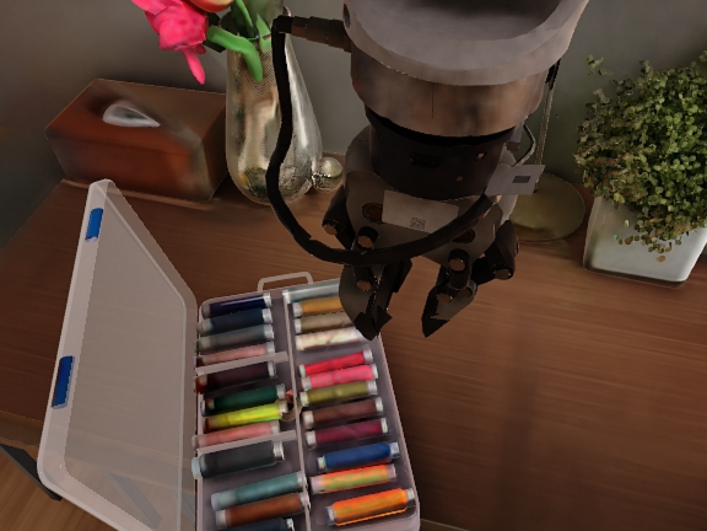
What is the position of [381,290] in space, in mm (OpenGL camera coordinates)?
(15, -14, -338)

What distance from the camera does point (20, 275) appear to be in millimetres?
659

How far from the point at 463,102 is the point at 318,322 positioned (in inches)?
14.02

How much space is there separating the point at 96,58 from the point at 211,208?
9.77 inches

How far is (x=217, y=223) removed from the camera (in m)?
0.694

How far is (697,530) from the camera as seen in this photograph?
1.472ft

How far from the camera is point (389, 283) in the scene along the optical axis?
351 mm

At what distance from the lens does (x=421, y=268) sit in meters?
0.631

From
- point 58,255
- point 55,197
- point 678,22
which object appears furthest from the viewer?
point 55,197

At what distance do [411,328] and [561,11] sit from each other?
0.412m

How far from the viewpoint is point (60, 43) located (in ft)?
2.498

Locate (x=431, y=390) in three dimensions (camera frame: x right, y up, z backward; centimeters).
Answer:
(6.7, -10.8, -53.8)

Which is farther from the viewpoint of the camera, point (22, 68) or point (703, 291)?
point (22, 68)

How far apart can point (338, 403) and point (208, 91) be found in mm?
441

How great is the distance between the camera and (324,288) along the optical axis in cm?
56.7

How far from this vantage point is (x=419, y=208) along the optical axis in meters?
0.273

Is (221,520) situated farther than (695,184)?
No
